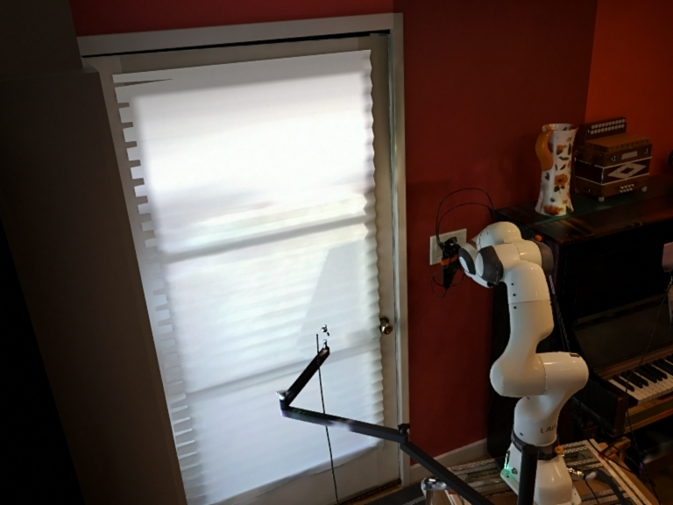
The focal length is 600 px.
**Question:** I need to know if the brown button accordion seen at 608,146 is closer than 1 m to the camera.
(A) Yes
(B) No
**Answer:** B

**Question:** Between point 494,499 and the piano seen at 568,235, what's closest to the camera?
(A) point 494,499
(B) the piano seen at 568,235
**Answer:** A

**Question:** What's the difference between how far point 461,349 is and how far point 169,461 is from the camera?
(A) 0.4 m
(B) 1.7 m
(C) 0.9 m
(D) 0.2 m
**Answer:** B

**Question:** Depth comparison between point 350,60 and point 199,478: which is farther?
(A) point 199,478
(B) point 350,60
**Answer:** A

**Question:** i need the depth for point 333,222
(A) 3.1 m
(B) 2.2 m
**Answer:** B

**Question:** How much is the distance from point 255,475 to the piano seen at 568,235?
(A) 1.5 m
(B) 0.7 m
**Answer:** A

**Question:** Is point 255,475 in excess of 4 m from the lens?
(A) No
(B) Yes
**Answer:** A

